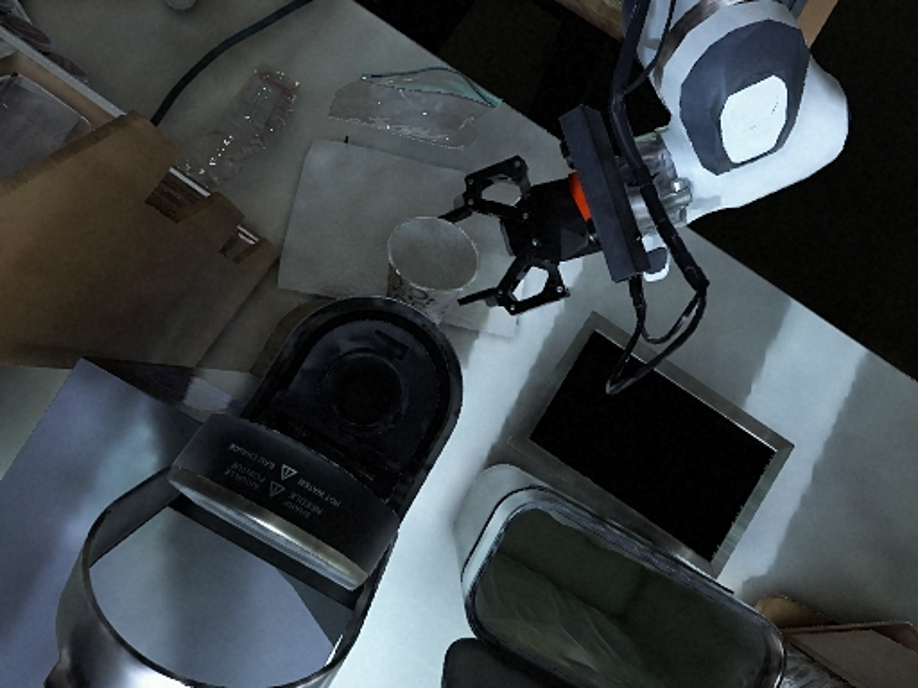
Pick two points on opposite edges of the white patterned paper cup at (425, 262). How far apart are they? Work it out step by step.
Physical size ≈ 8.3 cm
Edge pixels: (387, 242), (467, 285)
Size in the image = √((467 − 387)² + (285 − 242)²) = 91 px
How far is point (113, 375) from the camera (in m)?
0.307
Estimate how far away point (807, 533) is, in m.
0.652
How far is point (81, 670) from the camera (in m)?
0.194
